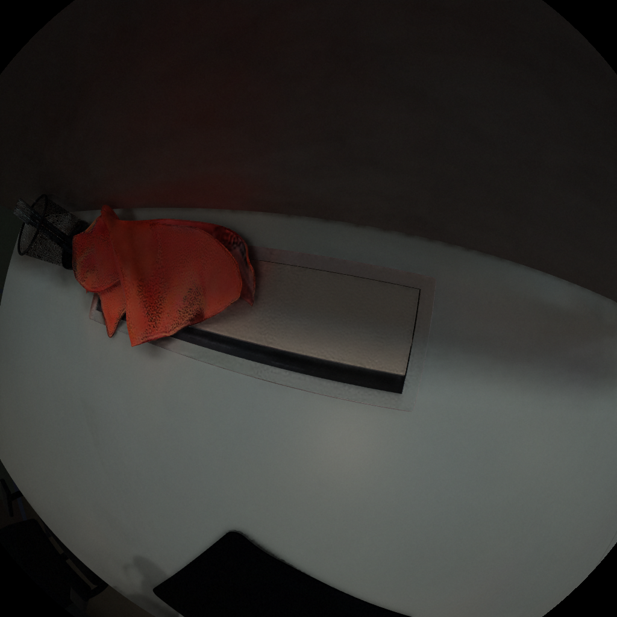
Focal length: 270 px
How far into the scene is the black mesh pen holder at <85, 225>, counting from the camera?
About 30.6 cm from the camera.
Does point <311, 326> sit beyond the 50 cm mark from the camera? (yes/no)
No.
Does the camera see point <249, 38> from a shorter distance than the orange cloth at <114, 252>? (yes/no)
Yes.
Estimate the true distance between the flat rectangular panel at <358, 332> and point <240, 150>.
Around 16.7 cm.
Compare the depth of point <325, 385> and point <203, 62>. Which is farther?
Point <325, 385> is more distant.
